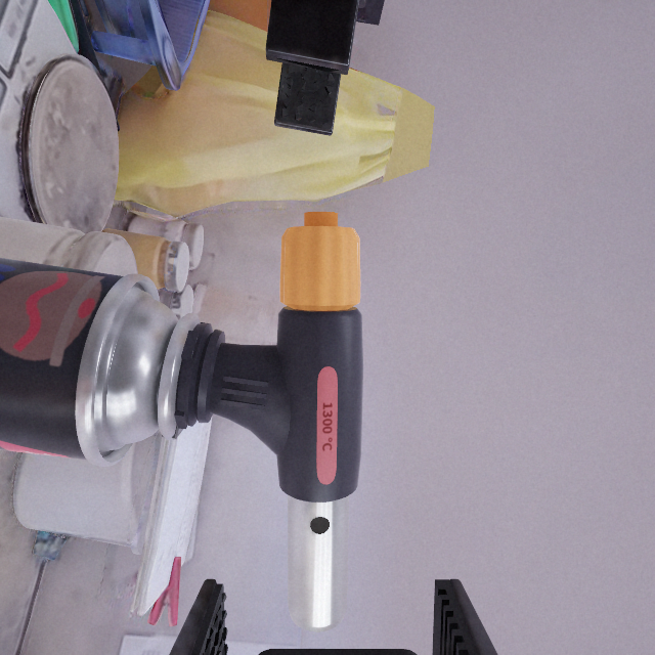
Q1. How much must you move, and which ways, to put your fingers on the surface at (111, 382)?
A1. 64 mm to the left, 67 mm up and 10 mm forward

Q2. Measure the gap from the fingertips to the surface at (225, 372).
A2. 79 mm

Q3. lateral/vertical alignment correction for the surface at (165, 198)
A3. 171 mm to the left and 170 mm up

